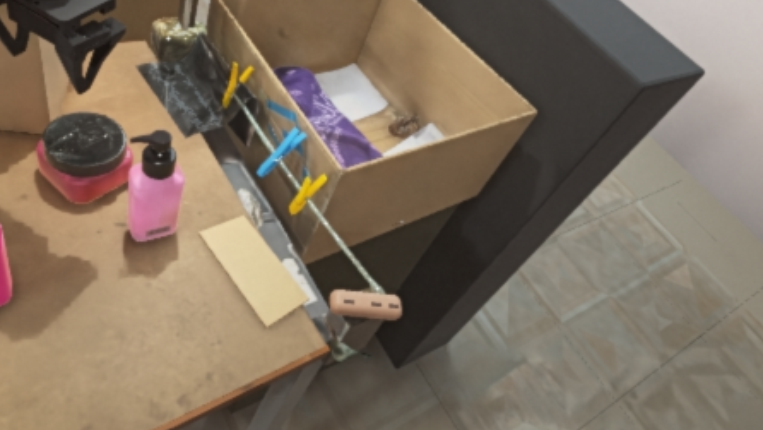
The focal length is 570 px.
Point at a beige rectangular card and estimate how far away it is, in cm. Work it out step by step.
Location: (236, 257)
Opposite edges: (222, 222), (287, 313)
Apparent size = sqrt((287 - 222)^2 + (313 - 222)^2) = 112 px
Actual size: about 14.7 cm
Depth = focal length * actual size / apparent size = 570 * 14.7 / 112 = 74.8 cm
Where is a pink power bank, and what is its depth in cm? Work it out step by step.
Location: (378, 302)
Opposite edges: (330, 301), (401, 308)
Apparent size = sqrt((401 - 330)^2 + (308 - 301)^2) = 71 px
Actual size: about 8.8 cm
Depth = focal length * actual size / apparent size = 570 * 8.8 / 71 = 70.6 cm
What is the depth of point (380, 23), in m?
1.231
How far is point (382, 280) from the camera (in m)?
1.284
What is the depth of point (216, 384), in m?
0.607
